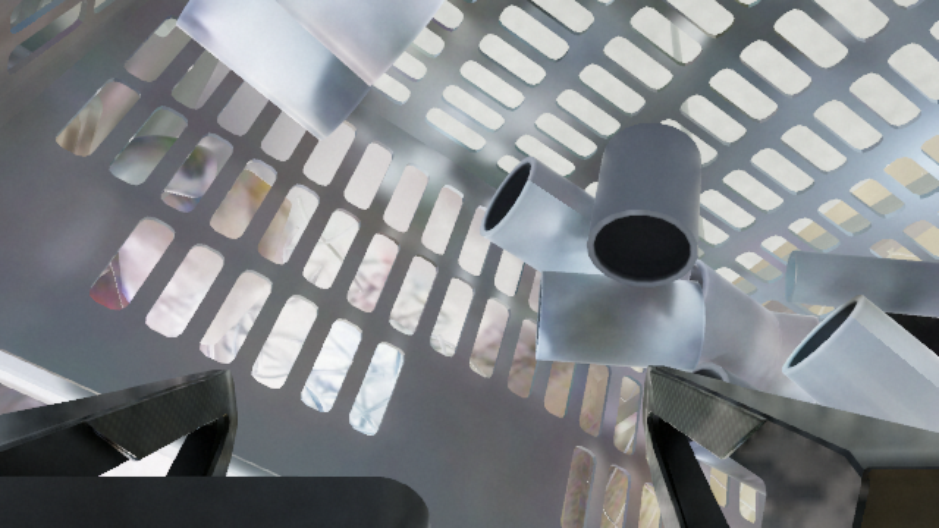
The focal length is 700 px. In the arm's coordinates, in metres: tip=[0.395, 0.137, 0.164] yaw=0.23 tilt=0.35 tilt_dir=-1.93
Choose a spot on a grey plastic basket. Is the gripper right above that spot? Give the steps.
Grey plastic basket: at (467, 478)
Spot straight below the gripper: (538, 100)
Gap right in the image ≈ -0.007 m
Gap up in the image ≈ -0.103 m
Image right, in the arm's axes = (cos(yaw), sin(yaw)) = (cos(0.23), sin(0.23)) = (0.974, 0.228)
Image up, in the arm's axes = (-sin(yaw), cos(yaw)) = (-0.228, 0.974)
Move = gap right × image right + gap up × image up = -0.007 × (0.974, 0.228) + (-0.103) × (-0.228, 0.974) = (0.017, -0.102) m
New position = tip + move = (0.395, 0.137) + (0.017, -0.102) = (0.412, 0.035) m
Distance to move = √(0.017² + (-0.102)²) = 0.103 m
Lined up (within 0.02 m)? 0.103 ≥ 0.02, so no
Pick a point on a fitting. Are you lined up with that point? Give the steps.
Fitting: at (622, 332)
Spot straight below the gripper: (538, 100)
Gap right in the image ≈ 0.045 m
Gap up in the image ≈ -0.067 m
Image right, in the arm's axes = (cos(yaw), sin(yaw)) = (cos(0.23), sin(0.23)) = (0.974, 0.228)
Image up, in the arm's axes = (-sin(yaw), cos(yaw)) = (-0.228, 0.974)
Move = gap right × image right + gap up × image up = 0.045 × (0.974, 0.228) + (-0.067) × (-0.228, 0.974) = (0.059, -0.055) m
New position = tip + move = (0.395, 0.137) + (0.059, -0.055) = (0.454, 0.082) m
Distance to move = √(0.059² + (-0.055)²) = 0.081 m
Lined up (within 0.02 m)? 0.081 ≥ 0.02, so no
